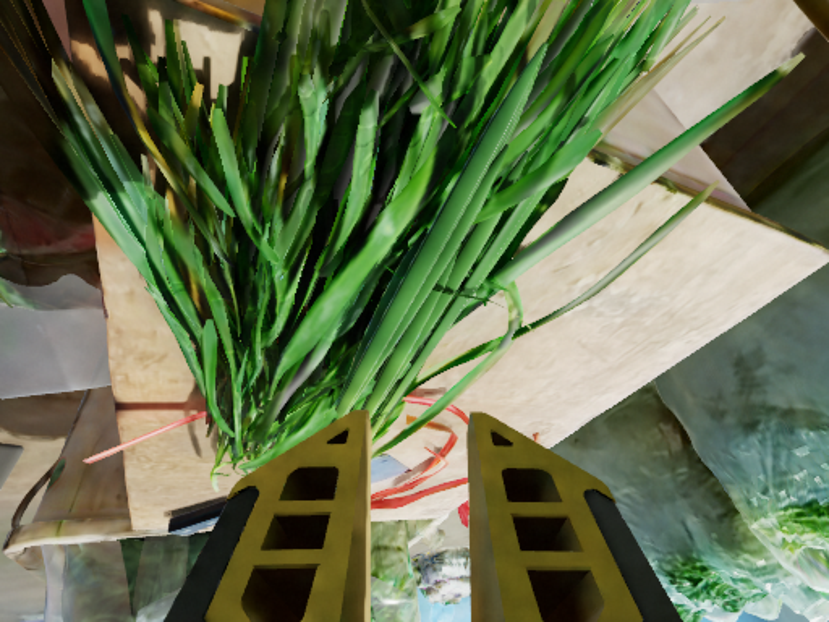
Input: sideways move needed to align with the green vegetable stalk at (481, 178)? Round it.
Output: Right by 2 centimeters.
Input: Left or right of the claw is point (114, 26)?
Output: Left.
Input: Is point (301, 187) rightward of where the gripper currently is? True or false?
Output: False.
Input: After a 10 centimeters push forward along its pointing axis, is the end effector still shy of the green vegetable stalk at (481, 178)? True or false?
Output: False.
